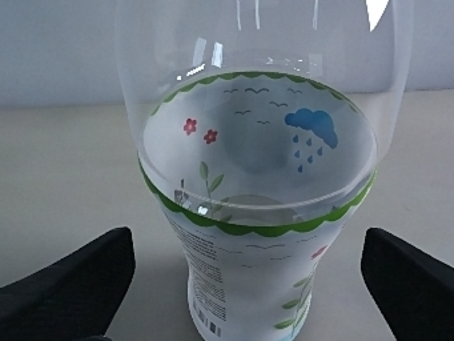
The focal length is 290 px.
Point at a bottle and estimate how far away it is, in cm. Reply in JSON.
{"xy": [228, 23], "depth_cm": 3.9}
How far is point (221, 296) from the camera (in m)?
0.107
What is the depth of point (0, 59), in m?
0.295
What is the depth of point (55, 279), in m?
0.079
